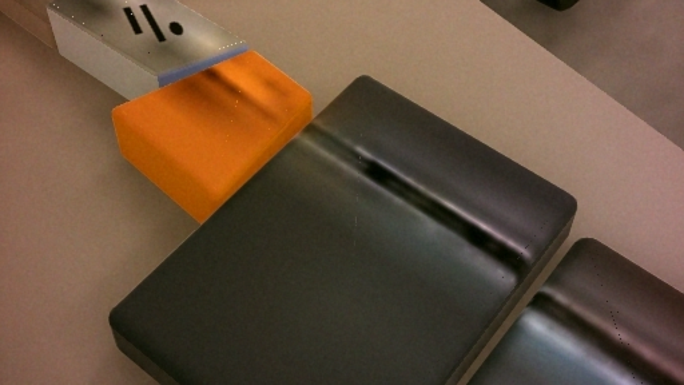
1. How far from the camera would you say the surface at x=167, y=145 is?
It's roughly 454 mm from the lens.
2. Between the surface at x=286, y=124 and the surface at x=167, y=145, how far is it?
56 mm or so.
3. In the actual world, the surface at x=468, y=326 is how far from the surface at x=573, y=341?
It's about 48 mm.
